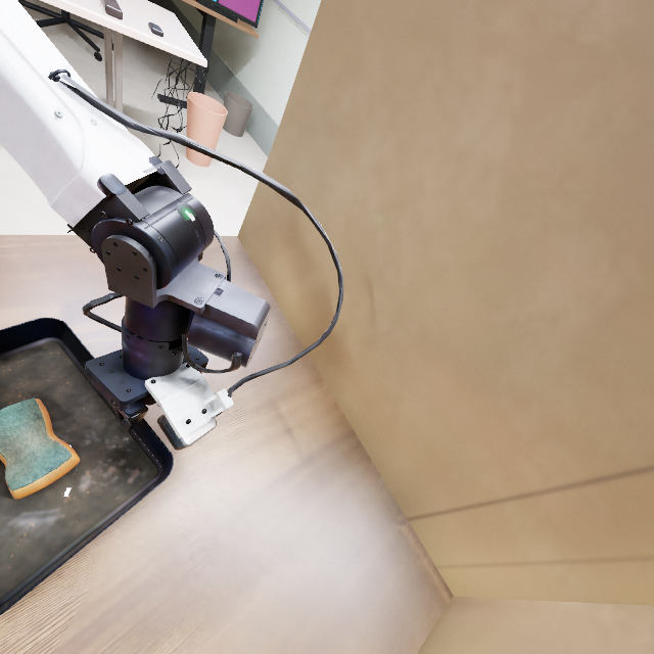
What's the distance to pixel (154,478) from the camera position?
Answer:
36.9 cm
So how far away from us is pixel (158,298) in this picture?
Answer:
23.8 cm
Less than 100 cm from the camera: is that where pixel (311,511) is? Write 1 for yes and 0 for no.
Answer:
1
